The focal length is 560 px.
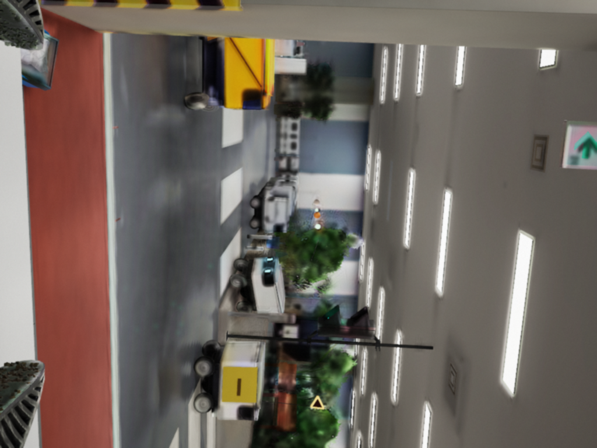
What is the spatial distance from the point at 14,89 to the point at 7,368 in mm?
428

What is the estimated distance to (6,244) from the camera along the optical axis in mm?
515

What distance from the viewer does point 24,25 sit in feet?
0.49

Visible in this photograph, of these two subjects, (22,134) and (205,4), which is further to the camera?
(205,4)

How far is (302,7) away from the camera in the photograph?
1987mm

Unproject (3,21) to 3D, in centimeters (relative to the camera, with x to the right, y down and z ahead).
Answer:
(-7.8, -5.4, 14.7)

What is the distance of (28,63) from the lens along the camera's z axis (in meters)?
1.91

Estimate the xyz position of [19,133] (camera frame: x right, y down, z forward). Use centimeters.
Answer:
(-26.5, -8.5, 52.8)

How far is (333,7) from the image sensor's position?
196.1cm

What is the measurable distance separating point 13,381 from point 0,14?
100 millimetres

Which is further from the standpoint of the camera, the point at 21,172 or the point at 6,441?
the point at 21,172

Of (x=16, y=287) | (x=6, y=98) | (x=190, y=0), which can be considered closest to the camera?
(x=6, y=98)

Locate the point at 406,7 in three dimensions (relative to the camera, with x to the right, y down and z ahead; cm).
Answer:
(37.7, -75.6, 194.3)

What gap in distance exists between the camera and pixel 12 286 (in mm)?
529

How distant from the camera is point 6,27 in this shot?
151 mm

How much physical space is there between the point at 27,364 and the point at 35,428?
49.4cm

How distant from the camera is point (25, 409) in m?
0.15

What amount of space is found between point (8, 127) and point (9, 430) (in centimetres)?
43.4

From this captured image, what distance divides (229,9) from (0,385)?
2.02 meters

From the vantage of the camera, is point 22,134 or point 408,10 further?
point 408,10

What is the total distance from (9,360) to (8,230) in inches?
4.92

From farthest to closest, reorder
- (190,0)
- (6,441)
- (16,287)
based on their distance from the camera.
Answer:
(190,0) > (16,287) > (6,441)

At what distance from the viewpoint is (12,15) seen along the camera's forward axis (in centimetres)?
14.4
